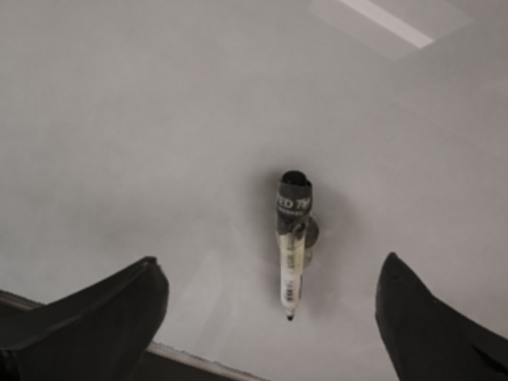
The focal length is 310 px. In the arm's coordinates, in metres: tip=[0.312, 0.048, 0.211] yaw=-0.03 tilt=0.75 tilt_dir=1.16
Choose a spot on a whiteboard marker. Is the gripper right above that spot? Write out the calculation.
Whiteboard marker: pixel (289, 213)
Where the gripper would land: (196, 306)
Offset right in the image ~ 0.024 m
Offset up in the image ~ 0.045 m
Image right, in the arm's axes = (cos(yaw), sin(yaw)) = (cos(-0.03), sin(-0.03)) = (1.000, -0.030)
Image up, in the arm's axes = (-sin(yaw), cos(yaw)) = (0.030, 1.000)
Move = offset right * image right + offset up * image up = 0.024 * (1.000, -0.030) + 0.045 * (0.030, 1.000) = (0.025, 0.044) m
New position = tip + move = (0.312, 0.048) + (0.025, 0.044) = (0.337, 0.092) m
Length of the move = sqrt(0.025**2 + 0.044**2) = 0.051 m
Lined up (within 0.02 m)? 0.051 >= 0.02, so no
